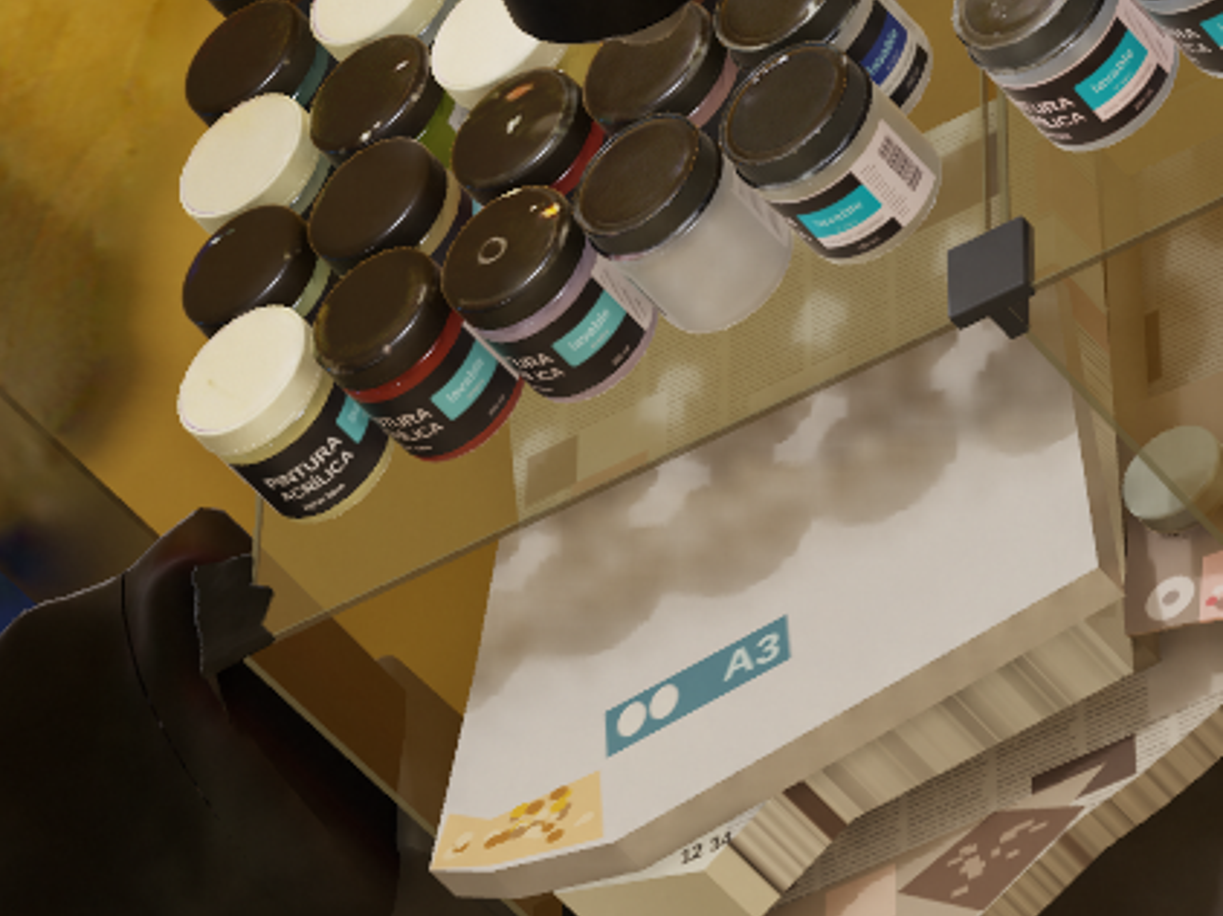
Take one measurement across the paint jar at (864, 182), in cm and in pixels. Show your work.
Real size ≈ 6.9 cm
Edges: (801, 240), (921, 132)
Apparent size = √((921 - 801)² + (240 - 132)²) = 161 px
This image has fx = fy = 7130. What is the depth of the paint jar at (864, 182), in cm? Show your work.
Depth = focal length · real size / apparent size = 7130 · 6.9 / 161 = 305.6 cm
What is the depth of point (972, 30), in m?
2.986
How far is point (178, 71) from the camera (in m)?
3.509
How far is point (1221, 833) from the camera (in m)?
3.373
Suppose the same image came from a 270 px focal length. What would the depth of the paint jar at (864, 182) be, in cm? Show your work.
Depth = focal length · real size / apparent size = 270 · 6.9 / 161 = 11.6 cm
